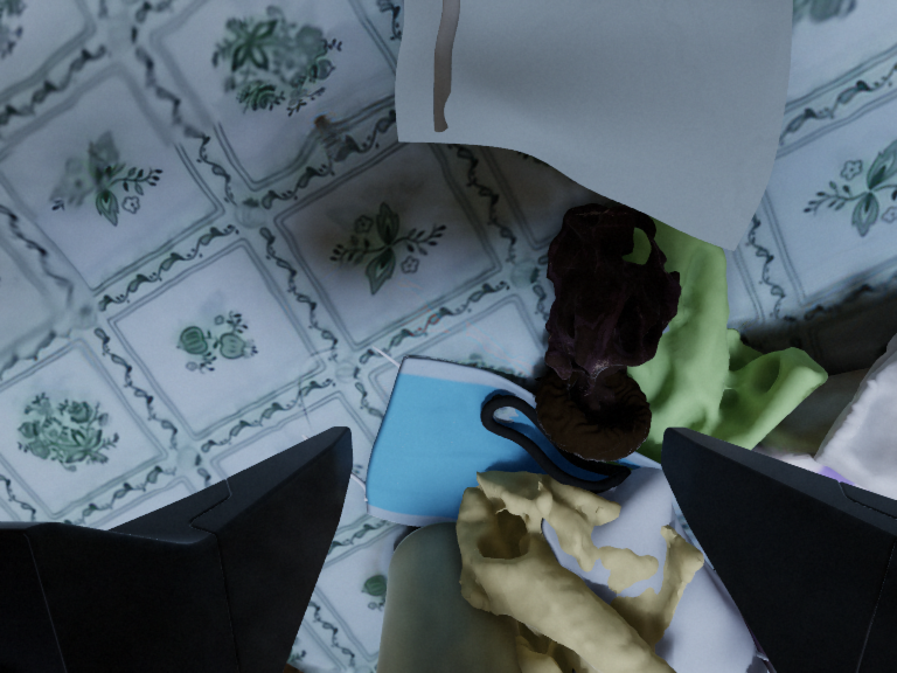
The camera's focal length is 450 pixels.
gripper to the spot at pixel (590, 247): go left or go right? right
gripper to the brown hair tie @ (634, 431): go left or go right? right
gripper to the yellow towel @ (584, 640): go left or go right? right
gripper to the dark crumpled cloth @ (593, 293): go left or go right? right
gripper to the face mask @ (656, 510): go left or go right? right
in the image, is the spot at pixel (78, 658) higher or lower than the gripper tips lower
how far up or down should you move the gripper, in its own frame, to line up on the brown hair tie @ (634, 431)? down 3.8 cm
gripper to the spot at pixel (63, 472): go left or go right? left
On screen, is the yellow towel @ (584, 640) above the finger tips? no
